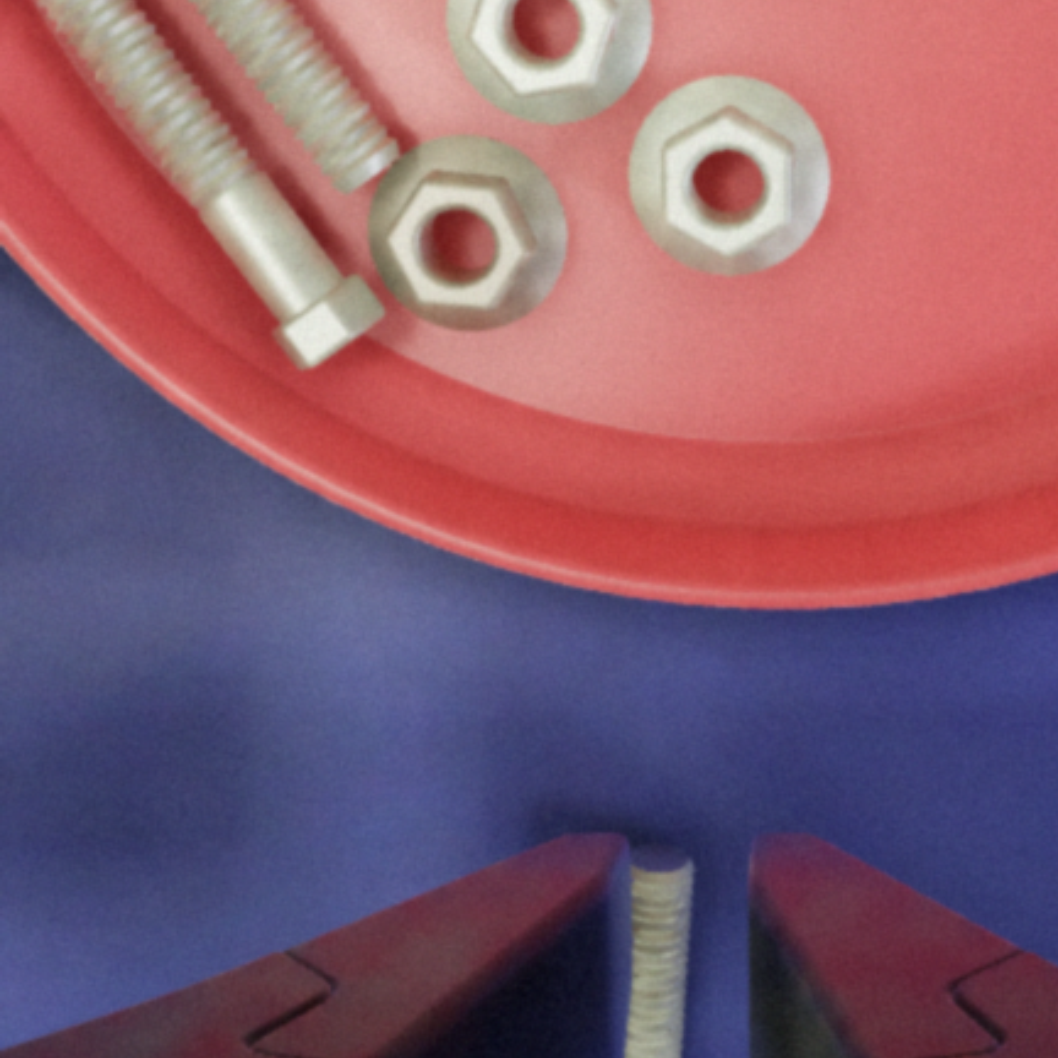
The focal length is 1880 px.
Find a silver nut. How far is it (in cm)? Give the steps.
Pixel: (672, 192)
Endpoints: (658, 105), (800, 247)
Size in pixels = sqrt((800 - 658)^2 + (247 - 105)^2) = 201 px
Real size: about 1.4 cm
Distance = focal length * real size / size in pixels = 1880 * 1.4 / 201 = 13.1 cm
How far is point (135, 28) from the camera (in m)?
0.124
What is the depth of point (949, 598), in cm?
14.4
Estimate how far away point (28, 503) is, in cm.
14.1
